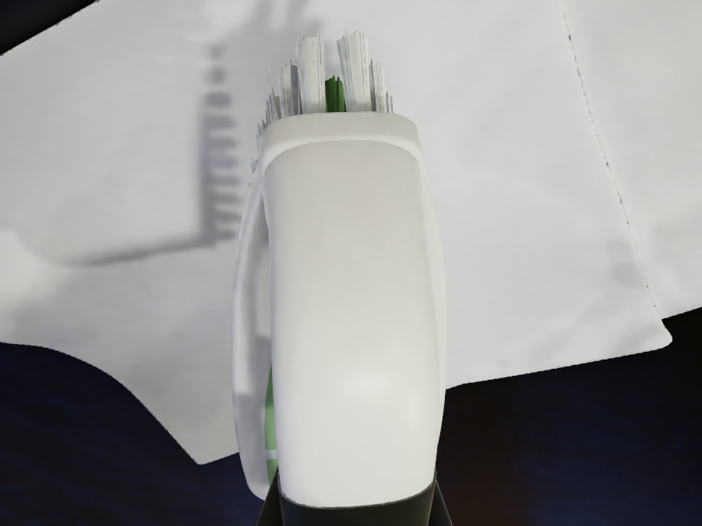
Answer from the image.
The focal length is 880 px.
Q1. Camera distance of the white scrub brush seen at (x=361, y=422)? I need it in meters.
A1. About 0.099 meters from the camera.

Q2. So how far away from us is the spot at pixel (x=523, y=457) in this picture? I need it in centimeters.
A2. Depth: 33.5 centimeters.

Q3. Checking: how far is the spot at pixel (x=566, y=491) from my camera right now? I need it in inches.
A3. Somewhere near 14.2 inches.

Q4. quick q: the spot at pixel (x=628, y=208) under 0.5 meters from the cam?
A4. yes

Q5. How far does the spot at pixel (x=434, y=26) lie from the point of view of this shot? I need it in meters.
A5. 0.175 meters from the camera.

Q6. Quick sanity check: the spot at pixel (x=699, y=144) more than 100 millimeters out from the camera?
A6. yes

